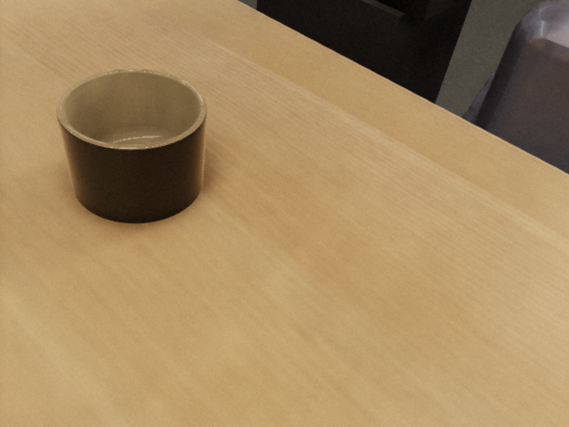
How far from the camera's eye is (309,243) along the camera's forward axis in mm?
227

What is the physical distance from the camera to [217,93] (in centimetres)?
30.0

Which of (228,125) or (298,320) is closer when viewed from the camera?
(298,320)

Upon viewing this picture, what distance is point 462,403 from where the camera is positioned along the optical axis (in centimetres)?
18.2

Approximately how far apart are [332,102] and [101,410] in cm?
20.4

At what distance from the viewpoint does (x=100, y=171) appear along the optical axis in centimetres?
20.3

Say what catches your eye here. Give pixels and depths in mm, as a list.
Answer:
- small cup (149, 160): 201 mm

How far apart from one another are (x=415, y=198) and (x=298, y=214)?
5.8cm

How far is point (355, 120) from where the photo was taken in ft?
0.977

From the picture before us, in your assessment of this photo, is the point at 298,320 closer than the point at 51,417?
No

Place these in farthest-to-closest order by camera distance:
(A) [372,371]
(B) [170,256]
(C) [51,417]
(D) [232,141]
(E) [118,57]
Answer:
(E) [118,57] → (D) [232,141] → (B) [170,256] → (A) [372,371] → (C) [51,417]

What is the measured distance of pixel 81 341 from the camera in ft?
0.595

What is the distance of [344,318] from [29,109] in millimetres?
184

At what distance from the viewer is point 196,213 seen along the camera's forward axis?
0.231 meters

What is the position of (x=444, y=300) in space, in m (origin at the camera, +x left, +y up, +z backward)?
(-0.062, -0.034, -0.213)

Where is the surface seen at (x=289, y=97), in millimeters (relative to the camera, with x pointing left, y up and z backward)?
(-3, 65, -307)

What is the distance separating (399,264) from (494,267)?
0.041 metres

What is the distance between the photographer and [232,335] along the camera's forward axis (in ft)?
0.623
